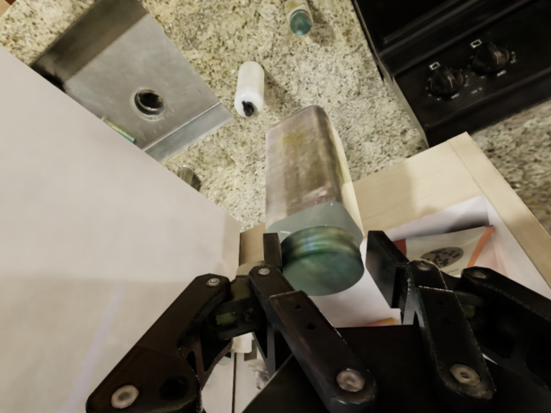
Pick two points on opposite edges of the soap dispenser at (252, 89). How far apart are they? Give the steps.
True size ~ 6.1 cm
Opposite edges: (236, 89), (263, 90)
Size in the image = sqrt((263 - 236)**2 + (90 - 89)**2) = 27 px
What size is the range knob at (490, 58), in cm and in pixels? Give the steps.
True size ~ 4.9 cm
Opposite edges: (483, 73), (497, 46)
Size in the image = sqrt((497 - 483)**2 + (73 - 46)**2) = 30 px
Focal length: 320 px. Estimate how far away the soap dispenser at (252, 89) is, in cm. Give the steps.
Depth = focal length * true size / size in the image = 320 * 6.1 / 27 = 72.3 cm
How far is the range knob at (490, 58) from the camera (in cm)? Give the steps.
Depth = focal length * true size / size in the image = 320 * 4.9 / 30 = 52.3 cm
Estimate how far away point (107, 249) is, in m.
0.206
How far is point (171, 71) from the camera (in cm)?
94.3
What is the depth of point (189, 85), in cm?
97.5
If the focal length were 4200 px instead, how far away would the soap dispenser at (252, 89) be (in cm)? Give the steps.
Depth = focal length * true size / size in the image = 4200 * 6.1 / 27 = 948.9 cm
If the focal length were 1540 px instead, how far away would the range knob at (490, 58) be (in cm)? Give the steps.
Depth = focal length * true size / size in the image = 1540 * 4.9 / 30 = 251.5 cm
